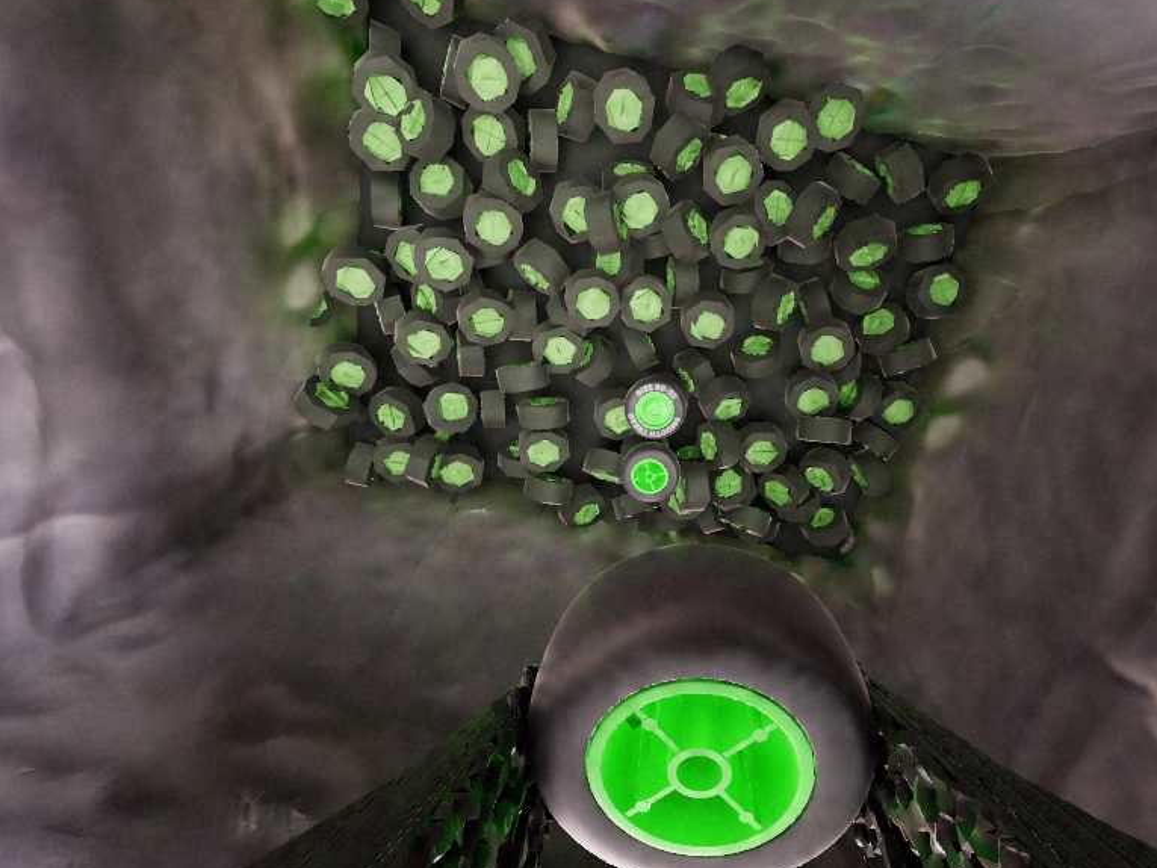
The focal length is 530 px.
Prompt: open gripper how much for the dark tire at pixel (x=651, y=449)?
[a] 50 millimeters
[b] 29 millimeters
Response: a

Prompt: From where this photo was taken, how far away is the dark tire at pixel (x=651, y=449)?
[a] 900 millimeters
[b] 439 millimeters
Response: b

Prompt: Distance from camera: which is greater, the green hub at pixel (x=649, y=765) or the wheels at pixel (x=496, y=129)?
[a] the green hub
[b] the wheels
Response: b

